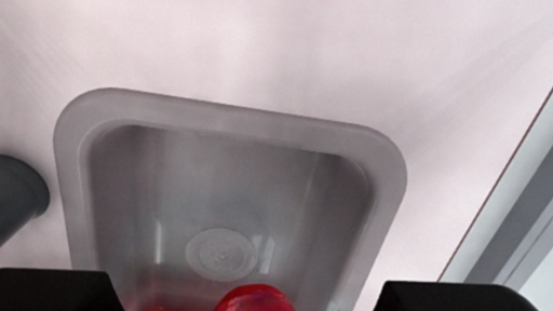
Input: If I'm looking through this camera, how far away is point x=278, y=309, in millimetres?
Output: Around 127 mm.
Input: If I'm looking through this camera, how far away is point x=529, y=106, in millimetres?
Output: Around 147 mm.
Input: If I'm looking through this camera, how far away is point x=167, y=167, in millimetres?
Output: Around 219 mm.
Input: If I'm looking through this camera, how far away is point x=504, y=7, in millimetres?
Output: Around 128 mm.
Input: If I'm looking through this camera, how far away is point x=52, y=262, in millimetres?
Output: Around 175 mm.
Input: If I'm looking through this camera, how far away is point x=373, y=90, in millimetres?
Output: Around 139 mm.
